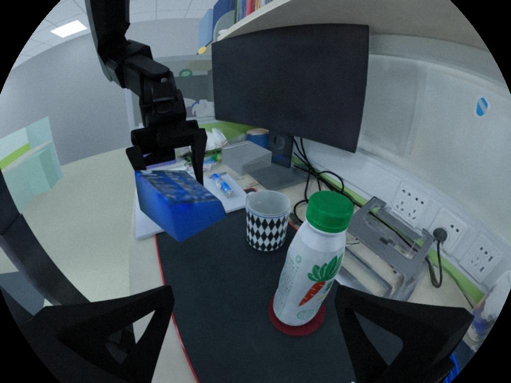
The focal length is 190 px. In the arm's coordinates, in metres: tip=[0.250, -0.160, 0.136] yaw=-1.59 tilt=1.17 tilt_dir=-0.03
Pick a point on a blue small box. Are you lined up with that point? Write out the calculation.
Blue small box: pixel (157, 193)
Spot straight below the gripper: (250, 351)
Offset right in the picture: about -0.100 m
Offset up in the picture: about 0.100 m
Picture right, in the arm's axes = (cos(yaw), sin(yaw)) = (cos(-1.59), sin(-1.59)) = (-0.019, -1.000)
Picture up, in the arm's axes = (-sin(yaw), cos(yaw)) = (1.000, -0.019)
Move = offset right * picture right + offset up * picture up = -0.100 * (-0.019, -1.000) + 0.100 * (1.000, -0.019) = (0.102, 0.098) m
Goal = tip + move = (0.250, -0.160) + (0.102, 0.098) = (0.352, -0.062) m
Distance to move = sqrt(0.102^2 + 0.098^2) = 0.141 m
Lined up (within 0.02 m)? 0.141 >= 0.02, so no
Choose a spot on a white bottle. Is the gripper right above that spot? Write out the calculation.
White bottle: pixel (297, 281)
Spot straight below the gripper: (250, 351)
Offset right in the picture: about 0.043 m
Offset up in the picture: about 0.048 m
Picture right, in the arm's axes = (cos(yaw), sin(yaw)) = (cos(-1.59), sin(-1.59)) = (-0.019, -1.000)
Picture up, in the arm's axes = (-sin(yaw), cos(yaw)) = (1.000, -0.019)
Move = offset right * picture right + offset up * picture up = 0.043 * (-0.019, -1.000) + 0.048 * (1.000, -0.019) = (0.047, -0.044) m
Goal = tip + move = (0.250, -0.160) + (0.047, -0.044) = (0.297, -0.204) m
Distance to move = sqrt(0.047^2 + (-0.044)^2) = 0.064 m
Lined up (within 0.02 m)? 0.064 >= 0.02, so no
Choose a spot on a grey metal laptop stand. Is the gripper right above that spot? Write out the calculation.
Grey metal laptop stand: pixel (408, 271)
Spot straight below the gripper: (250, 351)
Offset right in the picture: about 0.280 m
Offset up in the picture: about 0.078 m
Picture right, in the arm's axes = (cos(yaw), sin(yaw)) = (cos(-1.59), sin(-1.59)) = (-0.019, -1.000)
Picture up, in the arm's axes = (-sin(yaw), cos(yaw)) = (1.000, -0.019)
Move = offset right * picture right + offset up * picture up = 0.280 * (-0.019, -1.000) + 0.078 * (1.000, -0.019) = (0.073, -0.281) m
Goal = tip + move = (0.250, -0.160) + (0.073, -0.281) = (0.323, -0.441) m
Distance to move = sqrt(0.073^2 + (-0.281)^2) = 0.290 m
Lined up (within 0.02 m)? 0.290 >= 0.02, so no
